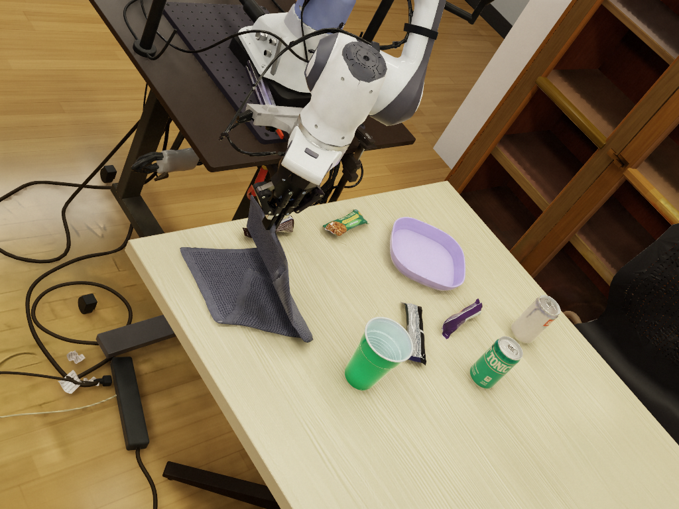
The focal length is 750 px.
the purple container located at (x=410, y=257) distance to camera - 5 feet.
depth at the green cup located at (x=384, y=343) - 4 feet.
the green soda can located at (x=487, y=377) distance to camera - 5 feet.
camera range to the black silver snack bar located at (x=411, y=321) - 5 feet.
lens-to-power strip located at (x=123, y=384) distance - 6 feet.
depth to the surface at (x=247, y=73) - 5 feet.
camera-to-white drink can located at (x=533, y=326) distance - 5 feet.
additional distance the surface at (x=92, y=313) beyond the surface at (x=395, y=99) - 3 feet.
